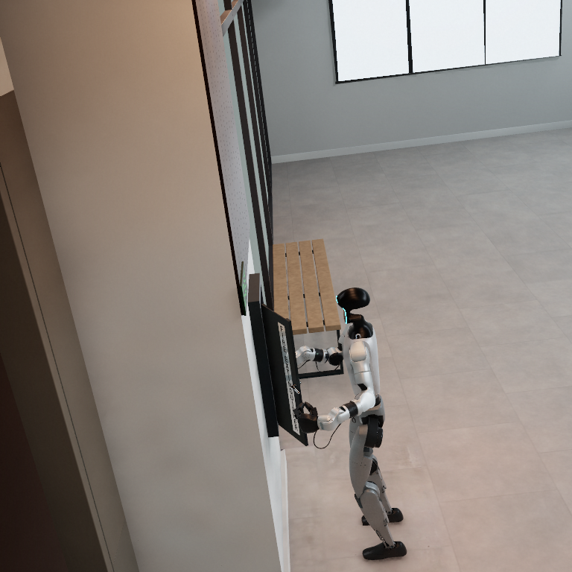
distance from the spot at pixel (227, 342) to the extinguisher cabinet door seen at (275, 328) (m)	0.4
distance from camera to the spot at pixel (227, 342) (m)	2.7
camera range gap the spot at pixel (535, 512) over the extinguisher cabinet door seen at (275, 328) (m)	0.6
straight-line distance the spot at pixel (123, 199) to the spot at pixel (506, 433) (m)	2.7
nearer of the spot at pixel (213, 409) and the spot at pixel (506, 433)	spot at pixel (213, 409)
